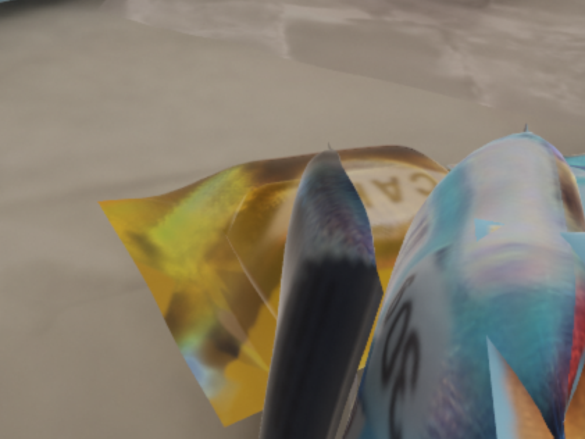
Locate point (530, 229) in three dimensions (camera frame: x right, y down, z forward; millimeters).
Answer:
(35, 2, 113)

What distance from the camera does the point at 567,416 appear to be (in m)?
0.09

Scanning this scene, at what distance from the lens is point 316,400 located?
0.342ft

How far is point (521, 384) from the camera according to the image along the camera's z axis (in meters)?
0.09

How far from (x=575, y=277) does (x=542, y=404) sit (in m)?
0.02

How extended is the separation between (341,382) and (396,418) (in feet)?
0.05

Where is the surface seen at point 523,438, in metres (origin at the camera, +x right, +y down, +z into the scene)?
(0.026, 0.025, 0.087)

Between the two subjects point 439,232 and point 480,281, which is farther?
point 439,232

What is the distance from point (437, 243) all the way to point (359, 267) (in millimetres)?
28

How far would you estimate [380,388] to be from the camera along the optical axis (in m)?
0.12

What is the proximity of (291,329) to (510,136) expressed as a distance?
2.60 inches

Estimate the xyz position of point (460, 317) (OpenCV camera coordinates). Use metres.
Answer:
(0.022, 0.013, 0.103)

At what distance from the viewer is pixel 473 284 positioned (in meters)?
0.10

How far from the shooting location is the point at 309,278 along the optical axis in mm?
106

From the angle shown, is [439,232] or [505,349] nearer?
[505,349]

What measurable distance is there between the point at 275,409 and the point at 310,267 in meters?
0.02

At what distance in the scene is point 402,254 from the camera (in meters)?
0.14

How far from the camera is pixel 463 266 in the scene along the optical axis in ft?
0.35

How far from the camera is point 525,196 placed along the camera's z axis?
0.412 feet

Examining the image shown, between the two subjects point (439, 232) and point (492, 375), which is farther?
point (439, 232)
